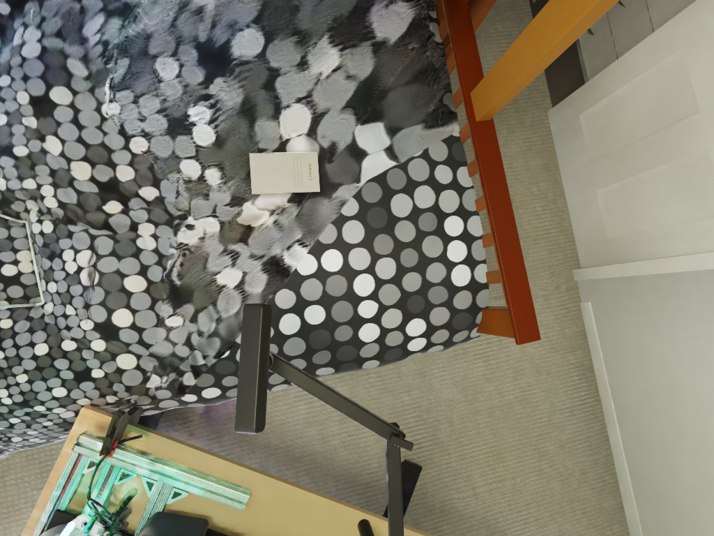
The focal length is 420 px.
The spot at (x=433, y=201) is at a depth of 44.7 inches.
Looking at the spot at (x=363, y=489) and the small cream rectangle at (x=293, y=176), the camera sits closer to the small cream rectangle at (x=293, y=176).
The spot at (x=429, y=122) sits 44.8 inches from the camera.
